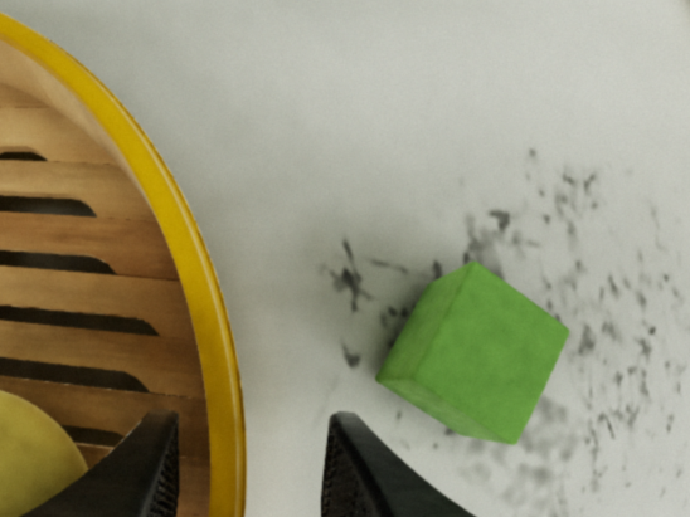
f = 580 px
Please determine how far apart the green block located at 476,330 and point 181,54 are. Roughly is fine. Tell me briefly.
Roughly 12 cm.
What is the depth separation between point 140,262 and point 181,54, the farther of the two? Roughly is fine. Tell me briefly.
Roughly 4 cm.
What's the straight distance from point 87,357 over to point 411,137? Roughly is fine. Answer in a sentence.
I'd say 12 cm.
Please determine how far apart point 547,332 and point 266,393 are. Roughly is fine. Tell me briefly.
Straight line: 8 cm.
